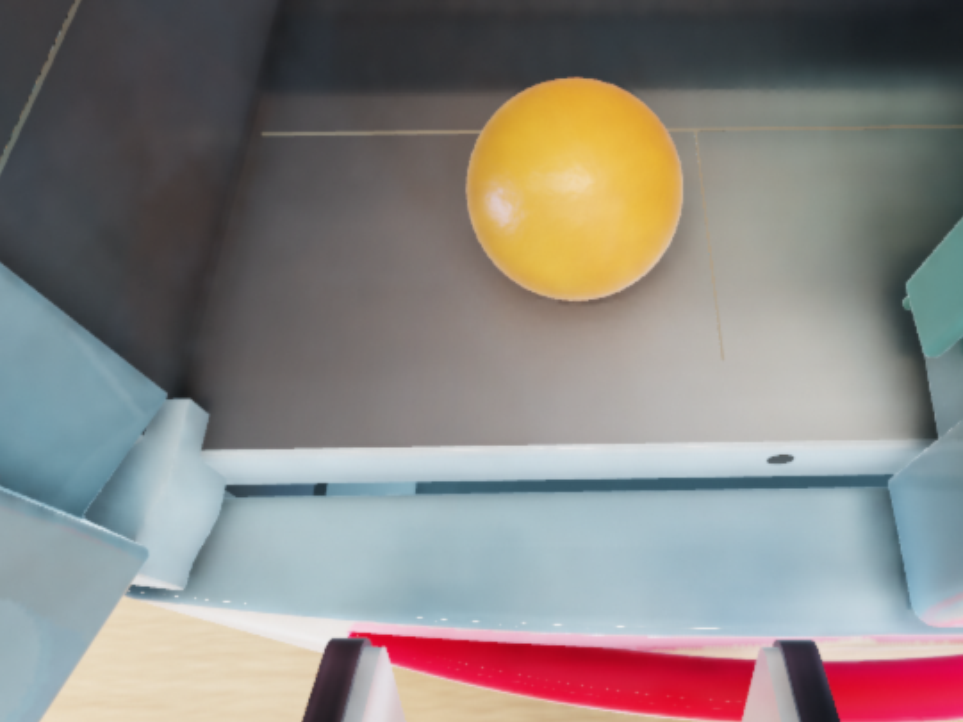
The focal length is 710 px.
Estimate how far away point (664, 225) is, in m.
0.153
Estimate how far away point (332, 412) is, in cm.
16.7
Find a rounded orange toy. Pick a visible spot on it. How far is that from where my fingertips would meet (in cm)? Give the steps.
Where the fingertips would meet: pixel (573, 675), depth ~ 11.2 cm
Rounded orange toy: pixel (587, 154), depth ~ 14.1 cm
Ahead = object depth - fingertip depth = 14.1 - 11.2 = 2.9 cm
Right of the fingertips ~ 0.2 cm
Down from the fingertips ~ -9.0 cm
Total distance = sqrt(ahead**2 + right**2 + down**2) = sqrt(2.9**2 + 0.2**2 + (-9.0)**2) = 9.5 cm
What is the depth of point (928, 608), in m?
0.153
